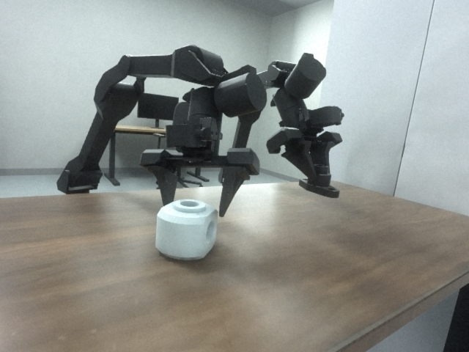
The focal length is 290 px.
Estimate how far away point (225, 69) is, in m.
0.499
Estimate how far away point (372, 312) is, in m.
0.328
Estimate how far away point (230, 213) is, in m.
0.623
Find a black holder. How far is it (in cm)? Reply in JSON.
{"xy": [317, 188], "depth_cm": 54.4}
